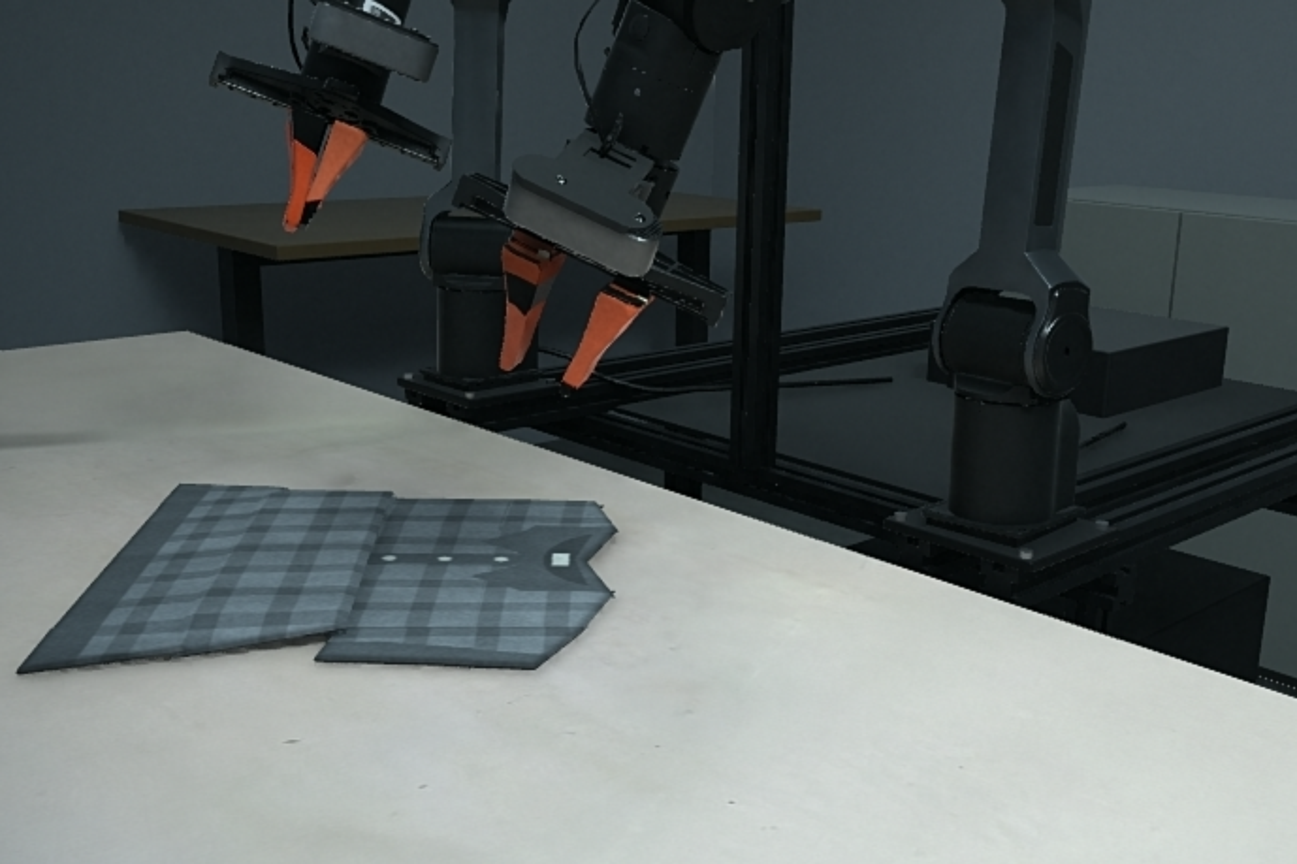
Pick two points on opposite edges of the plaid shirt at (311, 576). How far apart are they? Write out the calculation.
Physical size ≈ 30.9 cm
Edges: (96, 578), (596, 575)
Size in the image = √((596 - 96)² + (578 - 575)²) = 500 px
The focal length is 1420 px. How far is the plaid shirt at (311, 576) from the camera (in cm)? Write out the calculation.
Depth = focal length × physical size / size in the image = 1420 × 30.9 / 500 = 87.8 cm
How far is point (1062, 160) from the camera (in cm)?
93.3
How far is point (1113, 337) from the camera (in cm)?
152.3
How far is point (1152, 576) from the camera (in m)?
1.614
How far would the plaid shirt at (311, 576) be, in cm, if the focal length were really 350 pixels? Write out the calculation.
Depth = focal length × physical size / size in the image = 350 × 30.9 / 500 = 21.6 cm
